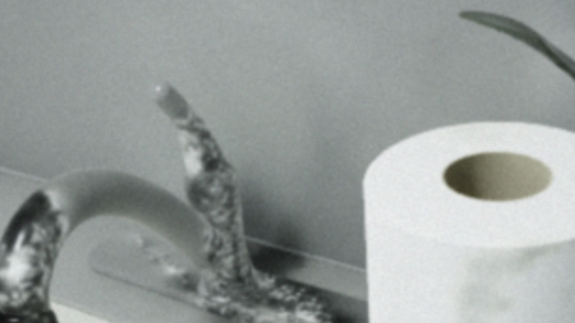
> how far away is the spot at (x=433, y=72) from the camera in this shot
In mm, please.
783 mm
> how far away is the spot at (x=547, y=25) from the camera in this shot
In mm, please.
721 mm
> how far away is the spot at (x=271, y=211) from the camera in this shot
In mm, please.
923 mm
> how far away is the spot at (x=513, y=245) from the camera in this shot
In mm, please.
378 mm
> how far away is the spot at (x=76, y=124) from the camera in this shot
In mm, please.
1012 mm
> how far away is the spot at (x=258, y=47) from the camera in this shot
In mm, please.
860 mm
